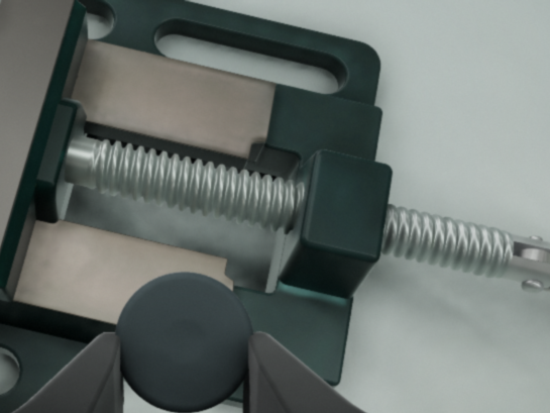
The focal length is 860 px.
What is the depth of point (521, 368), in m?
0.243
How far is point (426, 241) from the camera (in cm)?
21.2
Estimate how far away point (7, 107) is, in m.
0.208
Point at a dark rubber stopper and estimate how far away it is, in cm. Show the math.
Pixel: (204, 324)
Edges: (176, 272), (195, 411)
Size in pixels = √((195 - 176)² + (411 - 272)²) = 140 px
Physical size ≈ 1.9 cm
Depth = focal length × physical size / size in pixels = 860 × 1.9 / 140 = 11.7 cm
